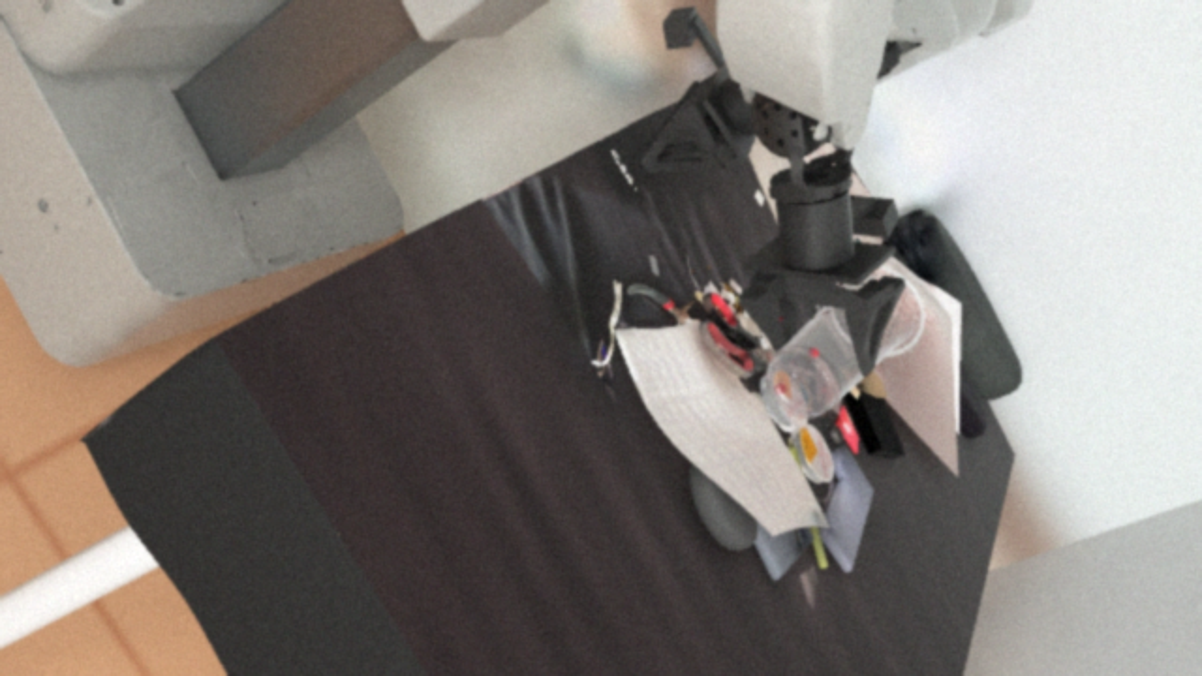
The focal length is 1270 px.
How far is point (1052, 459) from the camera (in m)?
1.89
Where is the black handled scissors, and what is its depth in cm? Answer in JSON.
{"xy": [710, 327], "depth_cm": 119.7}
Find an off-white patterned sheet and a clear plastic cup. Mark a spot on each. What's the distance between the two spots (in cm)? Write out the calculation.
Off-white patterned sheet: at (701, 387), depth: about 113.4 cm
Clear plastic cup: at (819, 357), depth: about 99.4 cm
Gap across the image: about 8.6 cm
Depth gap = 113.4 - 99.4 = 14.0 cm
Distance = sqrt(gap across the image^2 + depth gap^2) = sqrt(8.6^2 + 14.0^2) = 16.4 cm
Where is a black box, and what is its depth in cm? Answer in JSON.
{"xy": [883, 429], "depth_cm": 143.7}
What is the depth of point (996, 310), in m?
1.85
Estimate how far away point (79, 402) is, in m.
1.52
